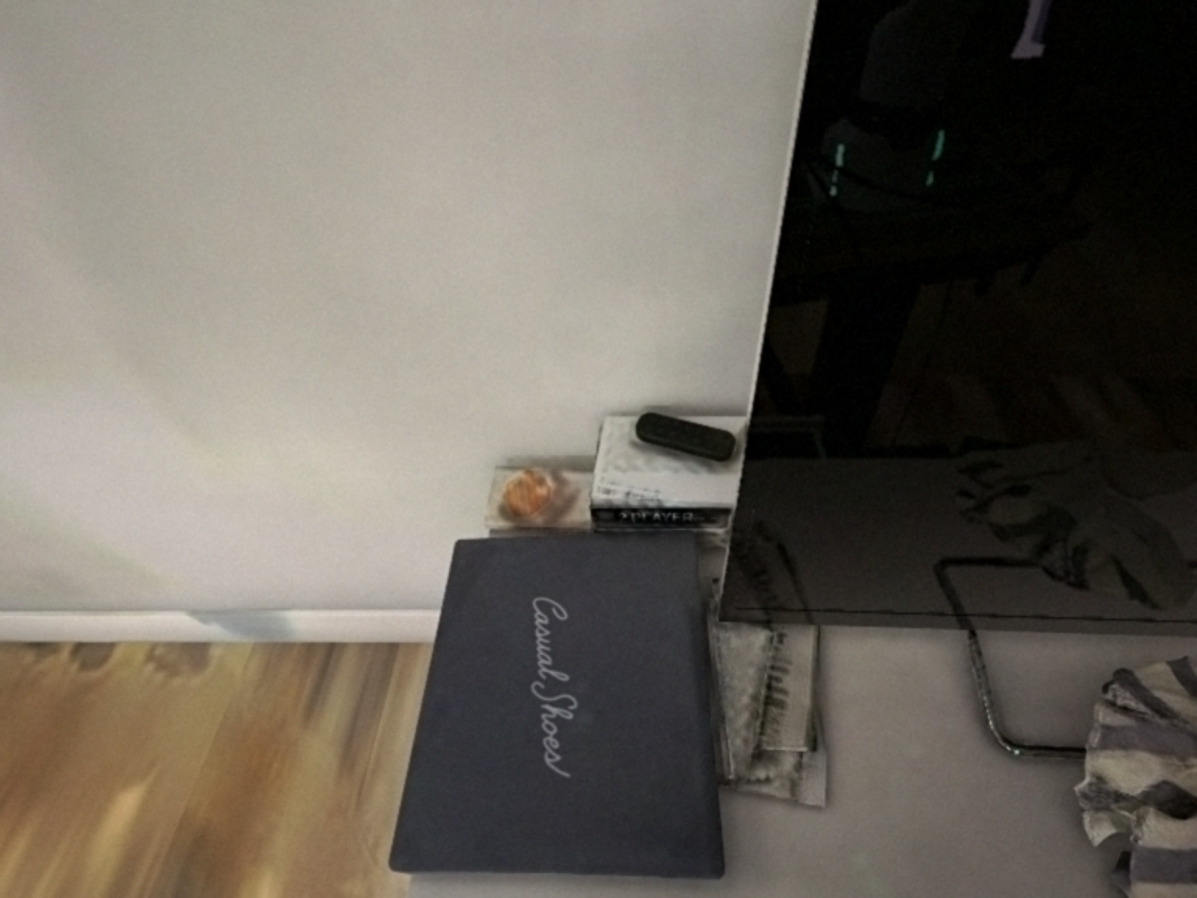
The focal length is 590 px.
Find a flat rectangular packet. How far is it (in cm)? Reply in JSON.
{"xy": [734, 649], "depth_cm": 56.8}
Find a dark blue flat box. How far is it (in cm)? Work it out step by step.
Location: (571, 749)
Endpoints: (556, 535), (556, 875)
Size in pixels = 875 − 535 = 340 px
Actual size ≈ 30.5 cm
Distance from the camera = focal length × actual size ÷ size in pixels = 590 × 30.5 ÷ 340 = 52.9 cm
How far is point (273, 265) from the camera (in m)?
0.564
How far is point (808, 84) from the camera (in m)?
0.228
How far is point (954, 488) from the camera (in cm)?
40.5
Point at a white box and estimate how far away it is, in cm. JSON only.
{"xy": [708, 532], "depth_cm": 64.9}
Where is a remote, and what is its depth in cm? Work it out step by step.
Location: (689, 437)
Endpoints: (635, 424), (735, 449)
Size in pixels = √((735 − 635)² + (449 − 424)²) = 103 px
Actual size ≈ 11.4 cm
Distance from the camera = focal length × actual size ÷ size in pixels = 590 × 11.4 ÷ 103 = 65.3 cm
